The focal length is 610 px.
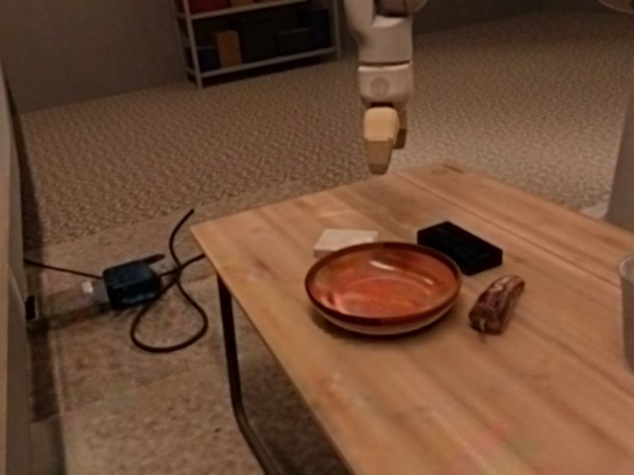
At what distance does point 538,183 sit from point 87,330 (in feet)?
5.537

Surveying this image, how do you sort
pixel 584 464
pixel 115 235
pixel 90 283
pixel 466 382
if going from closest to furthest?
pixel 584 464
pixel 466 382
pixel 90 283
pixel 115 235

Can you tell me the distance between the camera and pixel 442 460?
59.8 centimetres

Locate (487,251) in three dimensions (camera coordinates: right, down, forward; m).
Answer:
(0.250, 0.020, 0.912)

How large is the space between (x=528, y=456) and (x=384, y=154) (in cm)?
47.9

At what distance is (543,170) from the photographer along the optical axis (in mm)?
2459

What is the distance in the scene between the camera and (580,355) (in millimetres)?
723

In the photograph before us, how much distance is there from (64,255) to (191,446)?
3.827 feet

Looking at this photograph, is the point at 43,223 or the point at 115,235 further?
the point at 43,223

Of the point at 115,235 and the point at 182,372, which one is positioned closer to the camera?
the point at 182,372

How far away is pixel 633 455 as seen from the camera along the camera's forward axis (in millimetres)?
588

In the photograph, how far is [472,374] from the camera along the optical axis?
0.708 m

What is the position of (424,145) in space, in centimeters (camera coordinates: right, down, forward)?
(49.9, -43.0, 287.4)

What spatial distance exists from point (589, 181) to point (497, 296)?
5.760 ft

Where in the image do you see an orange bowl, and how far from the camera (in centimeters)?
[372,293], 86.5 centimeters

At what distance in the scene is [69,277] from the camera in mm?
1992

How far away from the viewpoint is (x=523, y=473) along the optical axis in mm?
578

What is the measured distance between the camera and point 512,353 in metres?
0.737
